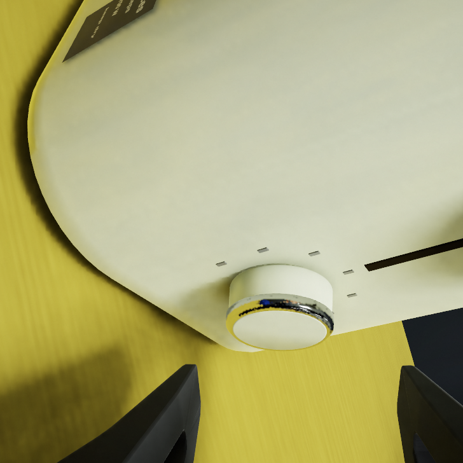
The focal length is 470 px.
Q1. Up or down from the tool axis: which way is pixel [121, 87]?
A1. Up.

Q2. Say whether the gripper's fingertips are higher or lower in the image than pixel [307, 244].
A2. Lower.

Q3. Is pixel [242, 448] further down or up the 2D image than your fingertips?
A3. Down.

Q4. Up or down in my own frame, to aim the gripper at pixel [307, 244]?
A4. Up.

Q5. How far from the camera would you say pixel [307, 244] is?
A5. 0.108 m.

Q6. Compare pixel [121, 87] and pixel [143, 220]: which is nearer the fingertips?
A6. Pixel [143, 220].

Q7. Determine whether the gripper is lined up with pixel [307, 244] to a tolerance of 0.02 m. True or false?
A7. False.

